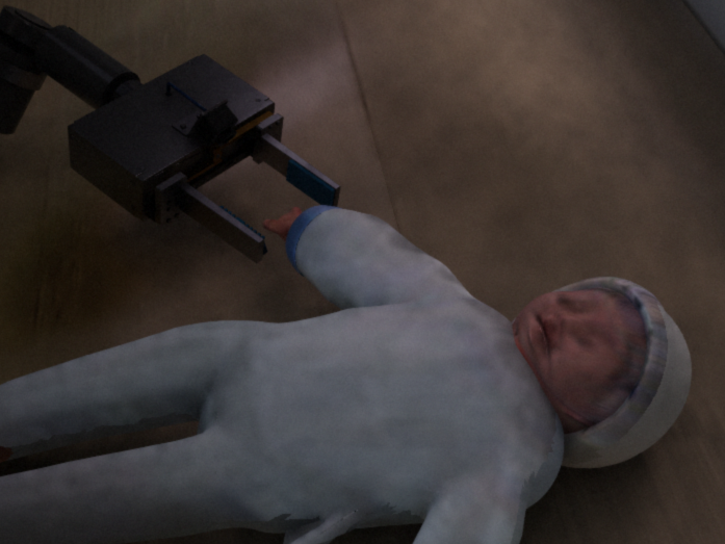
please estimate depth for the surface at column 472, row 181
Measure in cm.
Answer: 100.1 centimetres.
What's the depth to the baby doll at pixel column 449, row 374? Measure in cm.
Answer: 66.7 centimetres.
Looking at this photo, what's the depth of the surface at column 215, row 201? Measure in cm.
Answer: 97.9 centimetres.
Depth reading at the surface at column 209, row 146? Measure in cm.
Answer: 88.8 centimetres.
